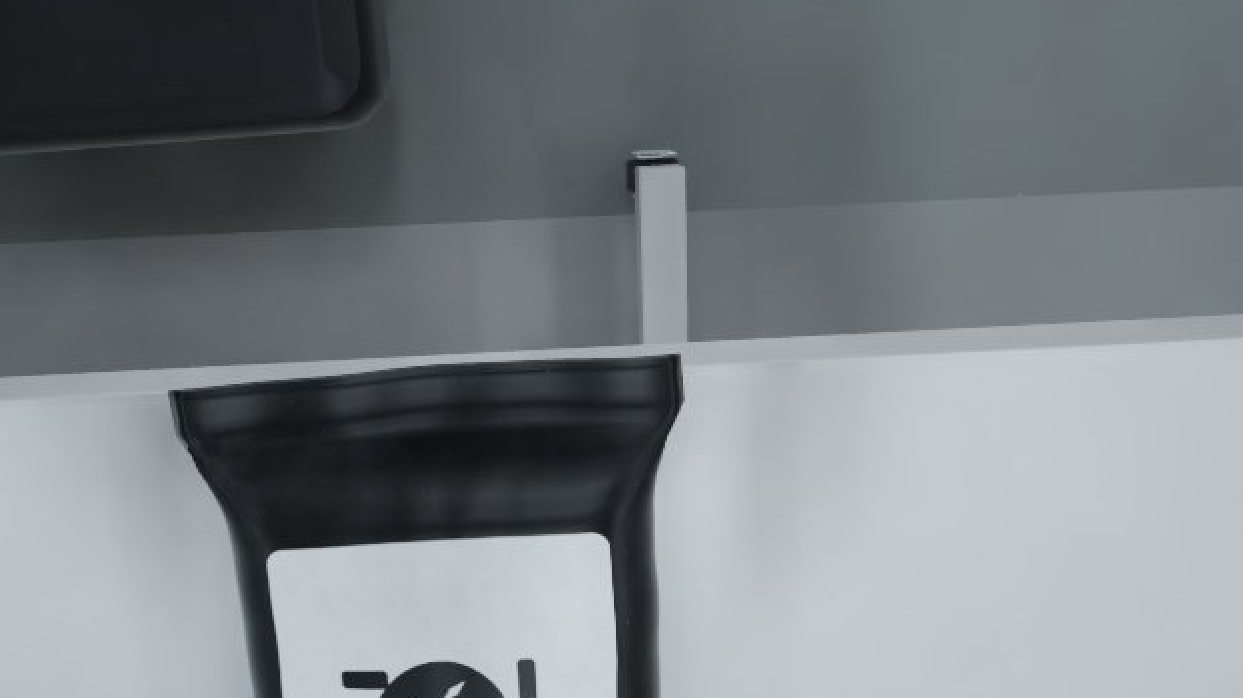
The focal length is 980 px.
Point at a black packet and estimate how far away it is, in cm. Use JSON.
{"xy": [371, 591], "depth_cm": 15.3}
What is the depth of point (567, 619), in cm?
15.3
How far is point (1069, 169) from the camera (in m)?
0.909
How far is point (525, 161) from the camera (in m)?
0.905
